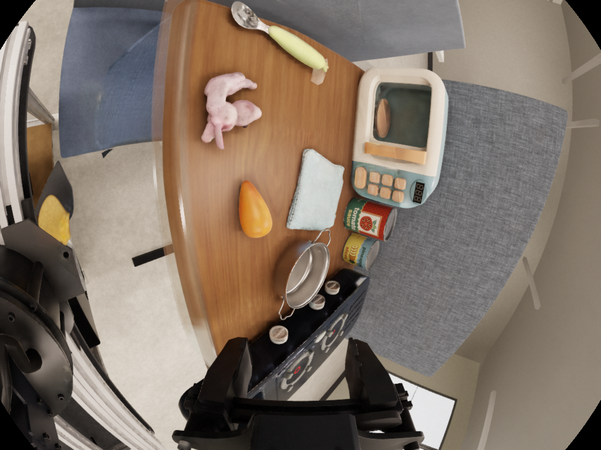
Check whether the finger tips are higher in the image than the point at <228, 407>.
yes
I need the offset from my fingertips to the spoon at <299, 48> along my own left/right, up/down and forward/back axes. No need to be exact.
right by 0 cm; up by 22 cm; forward by 16 cm
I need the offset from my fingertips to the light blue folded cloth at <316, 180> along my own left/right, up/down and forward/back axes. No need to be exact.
right by 2 cm; up by 7 cm; forward by 23 cm
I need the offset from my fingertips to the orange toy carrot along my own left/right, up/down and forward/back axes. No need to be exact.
left by 4 cm; up by 4 cm; forward by 13 cm
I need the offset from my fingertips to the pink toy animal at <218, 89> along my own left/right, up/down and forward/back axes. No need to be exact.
left by 6 cm; up by 16 cm; forward by 9 cm
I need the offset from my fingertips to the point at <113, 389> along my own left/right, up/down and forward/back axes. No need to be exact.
left by 23 cm; down by 14 cm; forward by 2 cm
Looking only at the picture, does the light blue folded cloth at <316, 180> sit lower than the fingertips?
no
